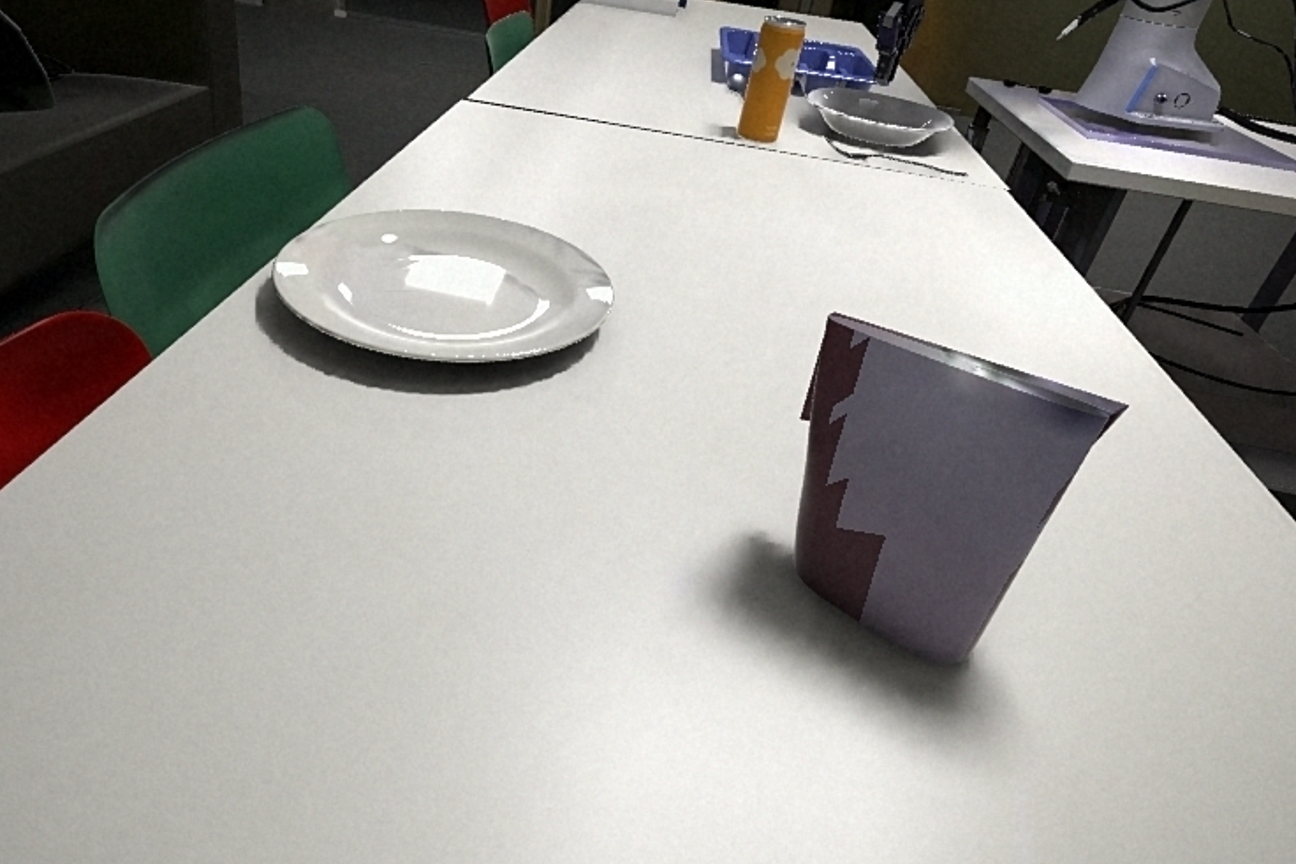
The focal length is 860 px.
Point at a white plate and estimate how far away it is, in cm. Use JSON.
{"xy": [918, 120], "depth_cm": 133.9}
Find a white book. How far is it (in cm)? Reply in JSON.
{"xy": [662, 2], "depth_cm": 208.4}
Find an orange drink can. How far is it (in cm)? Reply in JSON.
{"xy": [772, 44], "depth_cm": 112.5}
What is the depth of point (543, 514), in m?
0.476
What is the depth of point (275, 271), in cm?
63.4
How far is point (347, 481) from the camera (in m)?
0.481
